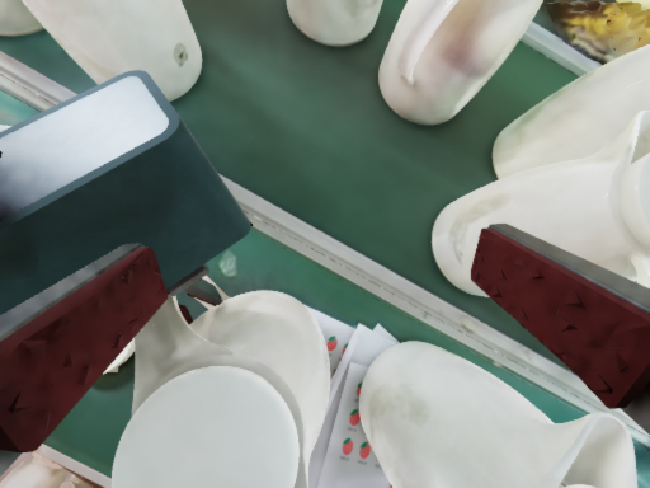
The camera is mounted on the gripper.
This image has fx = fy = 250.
For the point at (x=453, y=408) versus the point at (x=185, y=52), the deeper object is the point at (x=185, y=52).
The camera is separated from the point at (x=531, y=144) by 13.4 in.
Out of the paper sheet at (x=366, y=345) and the point at (x=400, y=109), the one further from the camera is the point at (x=400, y=109).
Along the camera's viewing axis, the point at (x=271, y=337) is 6.5 in out.
Between the point at (x=500, y=165) and the point at (x=238, y=311), the one that comes first in depth is the point at (x=238, y=311).
